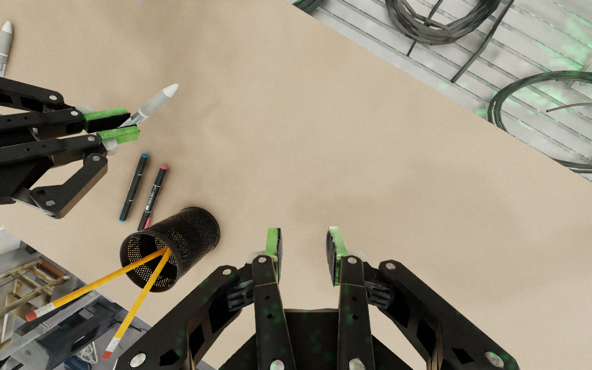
I'd like the distance from the camera to the black highlighter pen located at (156, 189). (in centimetres) Answer: 34.3
I'm trying to tell which is farther from the camera, the spot at pixel (567, 78) or the yellow pencil located at (117, 339). Answer: spot at pixel (567, 78)
Identify whichever of the spot at pixel (417, 366) and the yellow writing utensil located at (114, 274) lies farther from the camera. Answer: spot at pixel (417, 366)
Which is at a greater distance from the camera, the spot at pixel (457, 80) or the black mesh pen holder located at (201, 241)? Answer: spot at pixel (457, 80)
